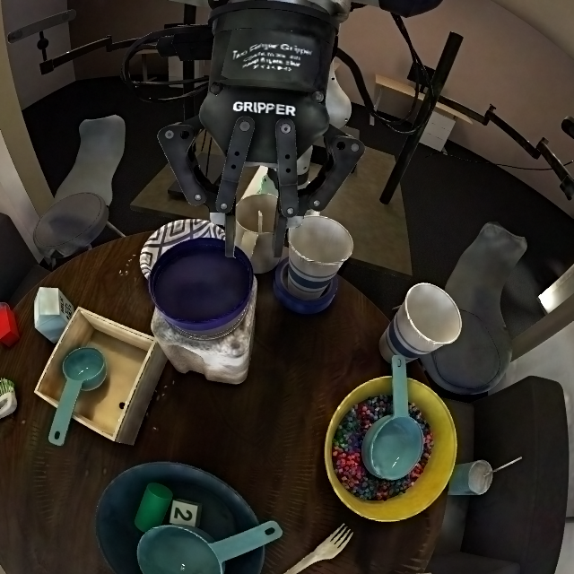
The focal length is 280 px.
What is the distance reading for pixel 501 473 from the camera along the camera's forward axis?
2.378 feet

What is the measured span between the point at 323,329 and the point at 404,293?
167.2 centimetres

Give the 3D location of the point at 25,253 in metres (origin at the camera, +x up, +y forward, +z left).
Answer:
(0.182, 1.054, 1.414)

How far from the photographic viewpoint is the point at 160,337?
24.9 cm

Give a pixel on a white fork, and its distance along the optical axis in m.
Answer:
(328,552), 0.224 m

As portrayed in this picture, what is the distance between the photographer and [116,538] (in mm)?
175

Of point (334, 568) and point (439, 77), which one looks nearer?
point (334, 568)

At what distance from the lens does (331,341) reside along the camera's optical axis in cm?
40.1

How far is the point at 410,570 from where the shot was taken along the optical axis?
8.34 inches

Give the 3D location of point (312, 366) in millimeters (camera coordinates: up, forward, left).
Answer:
(-109, 375, -35)

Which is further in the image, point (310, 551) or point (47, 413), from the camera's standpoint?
point (47, 413)

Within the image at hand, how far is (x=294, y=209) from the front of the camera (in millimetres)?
192

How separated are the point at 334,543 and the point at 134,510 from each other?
0.239 metres

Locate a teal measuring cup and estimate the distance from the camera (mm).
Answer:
[382,459], 291 mm

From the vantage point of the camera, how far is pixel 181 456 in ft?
0.920

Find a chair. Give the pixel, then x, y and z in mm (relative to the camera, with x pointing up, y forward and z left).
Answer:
(70, 216), at (410, 1270, 1262)

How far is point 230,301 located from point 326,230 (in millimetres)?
209

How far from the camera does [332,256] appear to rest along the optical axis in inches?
16.26

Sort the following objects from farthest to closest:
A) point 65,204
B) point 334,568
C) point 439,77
point 65,204
point 439,77
point 334,568

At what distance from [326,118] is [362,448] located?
12.51 inches

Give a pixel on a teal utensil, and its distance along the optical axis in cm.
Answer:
(77, 371), 29.5 cm
